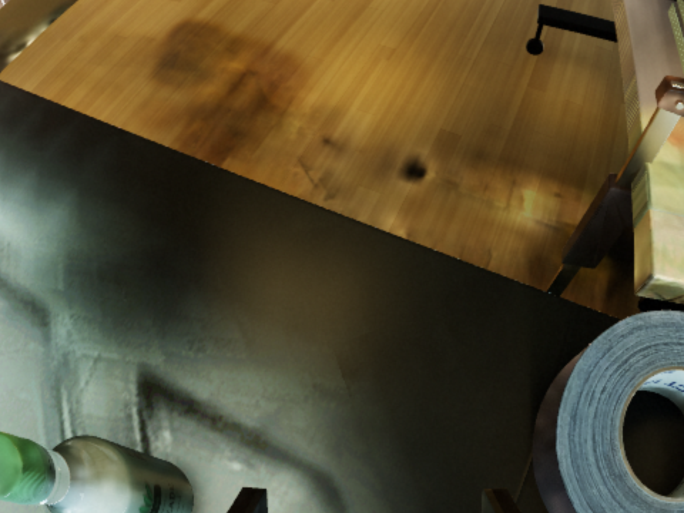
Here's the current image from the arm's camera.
**Question:** Still short of the green capped bottle at 117,482 after the jaws advance 60 millimetres straight ahead? Return a boolean.
**Answer:** False

**Question:** Still short of the surface at 117,282 after the jaws advance 80 millimetres straight ahead? Return a boolean.
**Answer:** True

**Question:** Still short of the surface at 416,318 after the jaws advance 300 millimetres straight ahead? Return a boolean.
**Answer:** False

**Question:** Still short of the surface at 6,250 after the jaws advance 300 millimetres straight ahead? Return a boolean.
**Answer:** False

**Question:** How do I reposition the tool tip sideways and up or down so it's aimed at the surface at 416,318 (millimetres)? Positive means right and up.
**Answer:** [+27, +48]

**Question:** Test item: indicate whether the green capped bottle at 117,482 is located left or right of the gripper.
**Answer:** left

